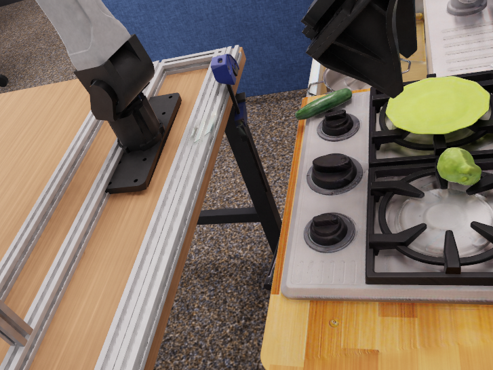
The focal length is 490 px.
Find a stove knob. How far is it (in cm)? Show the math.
Pixel: (321, 227)
Opposite edges: (309, 229), (347, 229)
Span in the image = 347 - 309 = 38 px
Physical span ≈ 3.6 cm
Depth = focal length * physical span / span in the image = 490 * 3.6 / 38 = 46.4 cm
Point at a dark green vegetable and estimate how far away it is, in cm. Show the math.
Pixel: (338, 97)
Opposite edges: (295, 116), (351, 91)
Span in the image = sqrt((351 - 295)^2 + (116 - 91)^2) = 61 px
Physical span ≈ 7.4 cm
Depth = focal length * physical span / span in the image = 490 * 7.4 / 61 = 59.4 cm
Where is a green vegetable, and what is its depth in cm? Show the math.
Pixel: (460, 159)
Opposite edges: (455, 182), (464, 149)
Span in the image = sqrt((464 - 455)^2 + (182 - 149)^2) = 34 px
Physical span ≈ 3.0 cm
Depth = focal length * physical span / span in the image = 490 * 3.0 / 34 = 43.2 cm
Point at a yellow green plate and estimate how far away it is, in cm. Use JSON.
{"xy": [458, 106], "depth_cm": 50.7}
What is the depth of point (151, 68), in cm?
62.8
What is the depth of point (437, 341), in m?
0.387
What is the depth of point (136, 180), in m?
0.646
